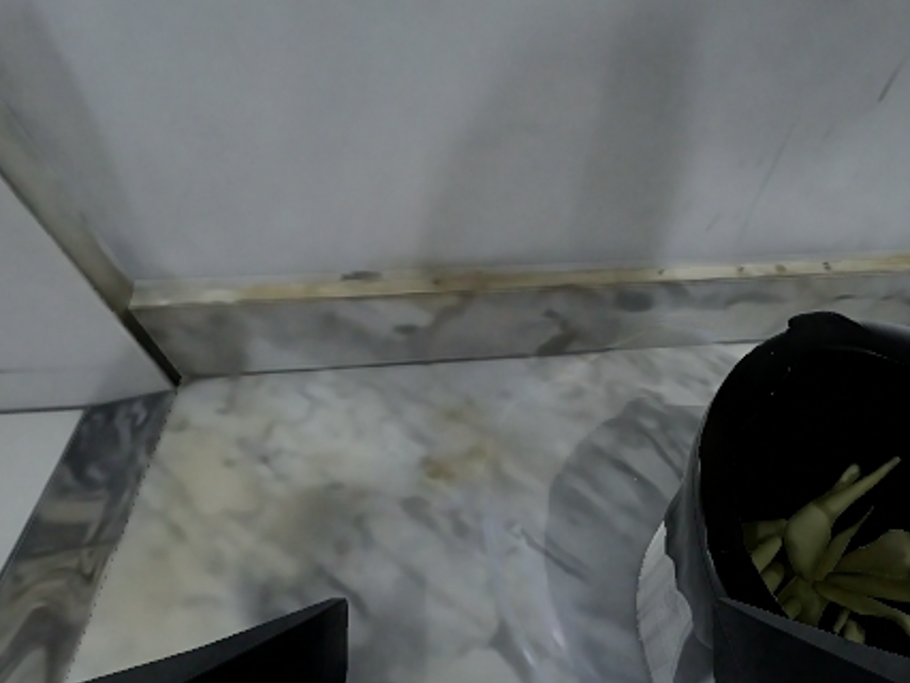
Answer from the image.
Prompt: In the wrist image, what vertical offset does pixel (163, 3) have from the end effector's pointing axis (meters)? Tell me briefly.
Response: Should be 0.233 metres up.

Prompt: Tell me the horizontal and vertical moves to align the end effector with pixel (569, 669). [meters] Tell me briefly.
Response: Go 0.036 metres to the right and 0.228 metres down.

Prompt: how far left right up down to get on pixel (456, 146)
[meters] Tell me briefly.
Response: The move is 0.051 metres to the left and 0.174 metres up.

